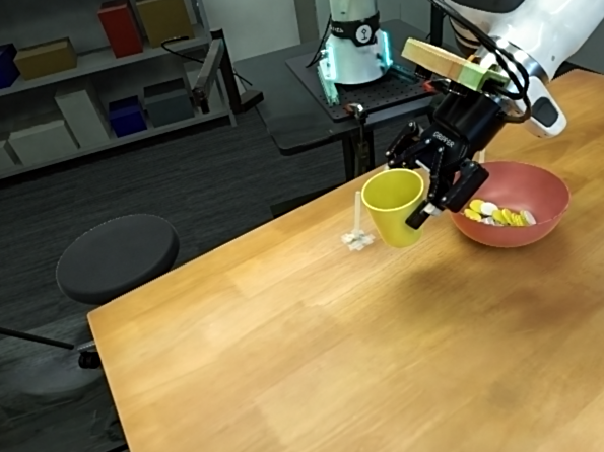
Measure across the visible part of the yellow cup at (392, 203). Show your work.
Physical size ≈ 10.1 cm
Opposite edges: (392, 169), (392, 247)
Size in the image = 247 - 169 = 78 px
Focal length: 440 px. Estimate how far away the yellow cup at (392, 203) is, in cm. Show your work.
Distance from the camera = focal length × physical size / size in the image = 440 × 10.1 / 78 = 57.0 cm
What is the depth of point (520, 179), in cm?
71.2
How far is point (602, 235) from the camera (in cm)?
64.6
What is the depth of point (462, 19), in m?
0.37
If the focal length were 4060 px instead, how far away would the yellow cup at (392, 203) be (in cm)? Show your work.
Distance from the camera = focal length × physical size / size in the image = 4060 × 10.1 / 78 = 525.7 cm
